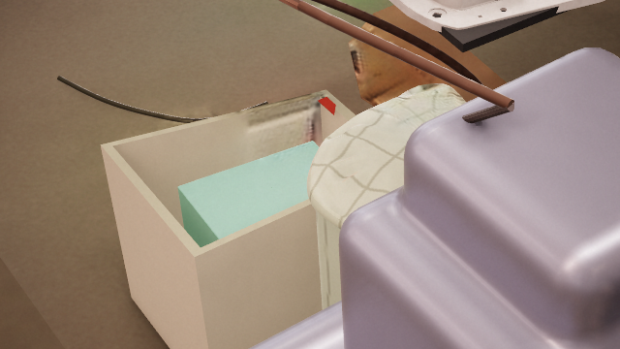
Say whether the spot at [147, 177] sits closer to the lens than the spot at [325, 341] does. Write 1 for yes and 0 for no. 0
How far is the spot at [136, 279] from me, looking through this camera? I need it in m. Number only. 1.85
distance camera the spot at [468, 347]
I need it in m. Number only. 0.92
Can you tell how far the spot at [556, 174] is from the camera? I need it in m. Number only. 0.93
